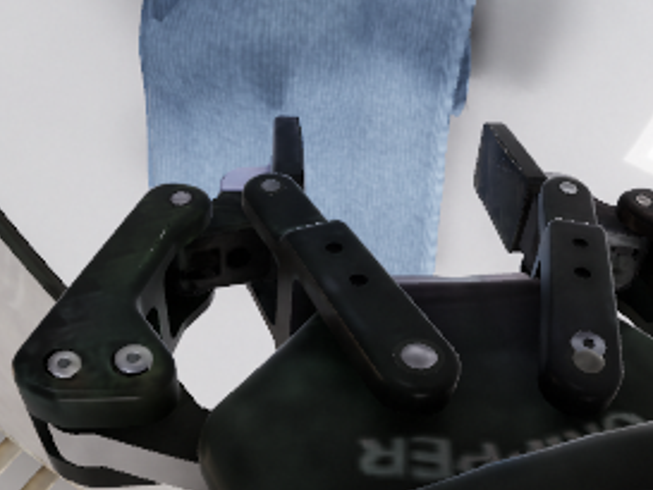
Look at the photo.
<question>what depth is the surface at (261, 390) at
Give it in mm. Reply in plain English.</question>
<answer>Approximately 79 mm.</answer>
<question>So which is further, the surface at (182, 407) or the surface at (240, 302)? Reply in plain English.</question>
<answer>the surface at (240, 302)</answer>
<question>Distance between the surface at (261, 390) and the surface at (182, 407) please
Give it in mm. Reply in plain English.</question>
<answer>The distance is about 14 mm.</answer>
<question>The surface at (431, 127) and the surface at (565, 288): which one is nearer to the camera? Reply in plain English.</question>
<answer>The surface at (565, 288) is in front.</answer>
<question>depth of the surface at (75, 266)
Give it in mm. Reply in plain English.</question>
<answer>That's 315 mm.</answer>
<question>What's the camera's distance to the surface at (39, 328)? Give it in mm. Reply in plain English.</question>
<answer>About 80 mm.</answer>
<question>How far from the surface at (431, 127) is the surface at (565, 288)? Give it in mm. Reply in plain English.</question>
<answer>It's about 111 mm.</answer>
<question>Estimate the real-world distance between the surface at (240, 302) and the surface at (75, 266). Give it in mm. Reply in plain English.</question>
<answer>Around 108 mm.</answer>
